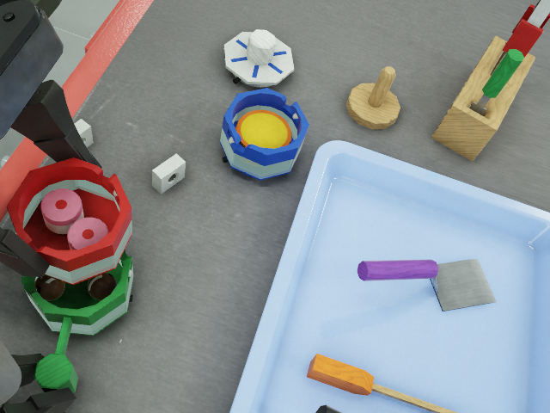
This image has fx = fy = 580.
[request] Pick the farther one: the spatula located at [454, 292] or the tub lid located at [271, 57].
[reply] The tub lid is the more distant one.
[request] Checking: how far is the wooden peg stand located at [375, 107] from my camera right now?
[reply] Looks like 25.3 inches.
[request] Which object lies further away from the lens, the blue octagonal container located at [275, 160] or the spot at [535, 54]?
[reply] My answer is the spot at [535, 54].
